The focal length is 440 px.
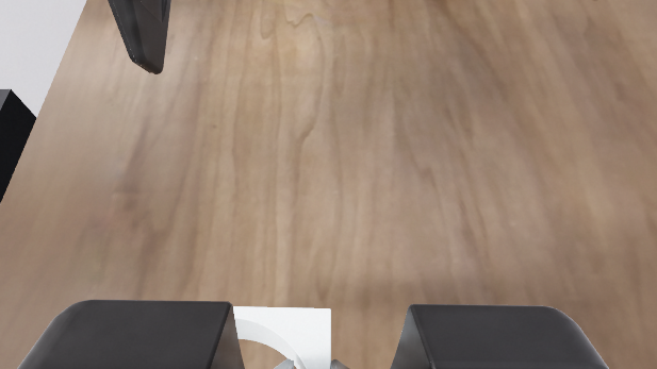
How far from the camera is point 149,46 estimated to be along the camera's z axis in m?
0.102

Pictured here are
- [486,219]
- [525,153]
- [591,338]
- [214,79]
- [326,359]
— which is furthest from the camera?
[214,79]

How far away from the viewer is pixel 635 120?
325 millimetres

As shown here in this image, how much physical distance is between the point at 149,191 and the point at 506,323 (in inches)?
11.42

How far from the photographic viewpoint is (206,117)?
0.336 m

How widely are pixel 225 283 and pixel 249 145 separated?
0.104m

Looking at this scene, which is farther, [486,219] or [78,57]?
[78,57]

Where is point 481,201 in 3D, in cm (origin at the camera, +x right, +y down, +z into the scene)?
(10.1, 1.1, 29.3)

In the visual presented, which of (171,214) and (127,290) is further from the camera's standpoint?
(171,214)

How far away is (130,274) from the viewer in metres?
0.272

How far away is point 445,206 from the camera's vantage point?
0.292 meters

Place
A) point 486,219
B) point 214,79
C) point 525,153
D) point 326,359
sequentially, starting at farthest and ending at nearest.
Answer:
point 214,79 > point 525,153 > point 486,219 > point 326,359

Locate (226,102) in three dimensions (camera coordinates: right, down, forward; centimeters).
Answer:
(-7.9, -6.4, 34.3)

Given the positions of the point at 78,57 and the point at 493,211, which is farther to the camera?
the point at 78,57

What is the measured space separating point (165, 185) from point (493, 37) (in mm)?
289

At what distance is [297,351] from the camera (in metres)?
0.147

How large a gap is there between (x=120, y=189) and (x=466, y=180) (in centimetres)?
23.8

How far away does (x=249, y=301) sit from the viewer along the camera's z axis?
262mm

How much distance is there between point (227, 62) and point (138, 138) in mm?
97

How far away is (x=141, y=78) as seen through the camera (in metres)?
0.359

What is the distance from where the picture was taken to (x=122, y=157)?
31.8cm

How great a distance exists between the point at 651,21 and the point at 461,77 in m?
0.181

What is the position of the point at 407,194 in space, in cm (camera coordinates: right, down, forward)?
(5.3, 0.6, 29.7)
